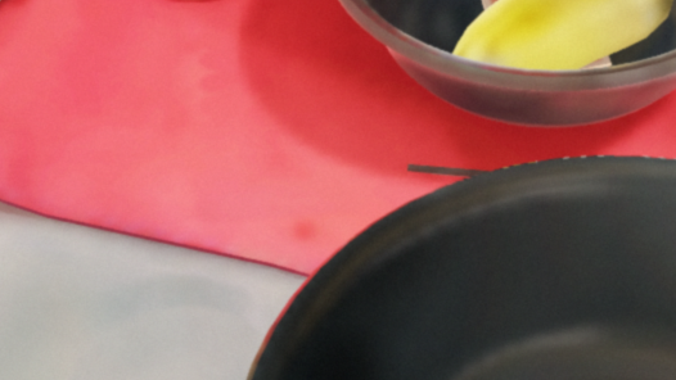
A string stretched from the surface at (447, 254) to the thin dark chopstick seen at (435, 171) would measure 214 millimetres.
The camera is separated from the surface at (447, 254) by 392 millimetres.
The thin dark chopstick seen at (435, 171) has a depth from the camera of 604 millimetres.
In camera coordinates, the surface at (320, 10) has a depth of 686 millimetres.
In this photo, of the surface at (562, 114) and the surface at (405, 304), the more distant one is the surface at (562, 114).
